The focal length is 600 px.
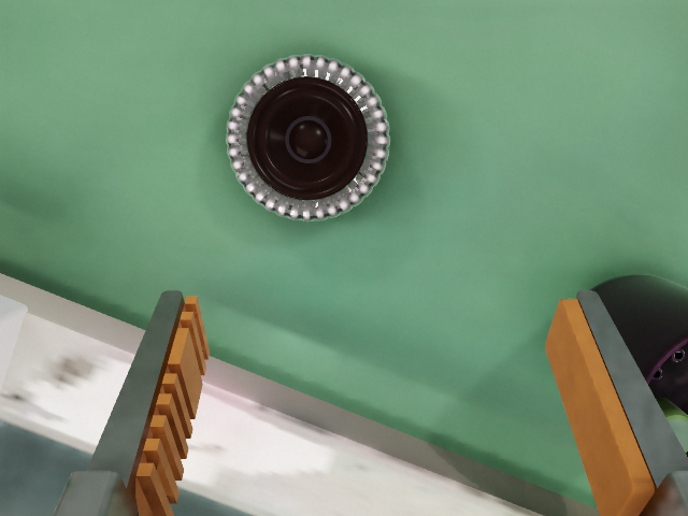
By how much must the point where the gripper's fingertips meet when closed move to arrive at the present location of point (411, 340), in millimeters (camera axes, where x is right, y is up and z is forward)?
(22, -23, 139)

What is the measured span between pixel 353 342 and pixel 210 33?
138 mm

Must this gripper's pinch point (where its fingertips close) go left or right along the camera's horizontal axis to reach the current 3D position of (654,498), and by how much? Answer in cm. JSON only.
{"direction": "right", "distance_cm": 3.7}

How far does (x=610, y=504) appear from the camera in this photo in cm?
9.2

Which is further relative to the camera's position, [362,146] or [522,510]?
[522,510]

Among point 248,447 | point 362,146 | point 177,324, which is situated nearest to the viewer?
point 177,324

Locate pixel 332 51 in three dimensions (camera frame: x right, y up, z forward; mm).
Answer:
(-4, 81, 236)

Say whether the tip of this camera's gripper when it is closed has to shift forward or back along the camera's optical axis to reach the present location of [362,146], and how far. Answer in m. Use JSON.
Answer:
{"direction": "forward", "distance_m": 0.101}

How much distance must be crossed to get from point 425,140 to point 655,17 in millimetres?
99

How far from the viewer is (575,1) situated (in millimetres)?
230

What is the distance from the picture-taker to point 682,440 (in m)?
0.183

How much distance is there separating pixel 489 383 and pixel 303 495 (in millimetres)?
91

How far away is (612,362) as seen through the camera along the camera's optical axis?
0.100 m

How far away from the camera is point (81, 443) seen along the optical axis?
24.1 centimetres

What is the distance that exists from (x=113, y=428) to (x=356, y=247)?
0.167 m

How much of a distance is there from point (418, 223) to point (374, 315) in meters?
0.043

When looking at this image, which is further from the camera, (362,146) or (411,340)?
(411,340)

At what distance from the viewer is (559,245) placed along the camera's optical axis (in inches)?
9.76

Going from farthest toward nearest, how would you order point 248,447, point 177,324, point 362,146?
point 248,447 → point 362,146 → point 177,324

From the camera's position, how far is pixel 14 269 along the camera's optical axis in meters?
0.254

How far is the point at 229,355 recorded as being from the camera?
0.260 meters

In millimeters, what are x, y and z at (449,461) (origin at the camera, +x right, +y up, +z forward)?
(45, -87, 255)

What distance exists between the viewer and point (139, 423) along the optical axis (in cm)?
9.2

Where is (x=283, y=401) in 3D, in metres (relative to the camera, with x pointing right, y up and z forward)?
(-0.025, -0.059, 0.247)

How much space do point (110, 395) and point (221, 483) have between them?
5.7 cm

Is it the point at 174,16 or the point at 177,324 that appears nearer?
the point at 177,324

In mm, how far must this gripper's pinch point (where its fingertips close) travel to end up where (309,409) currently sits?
143
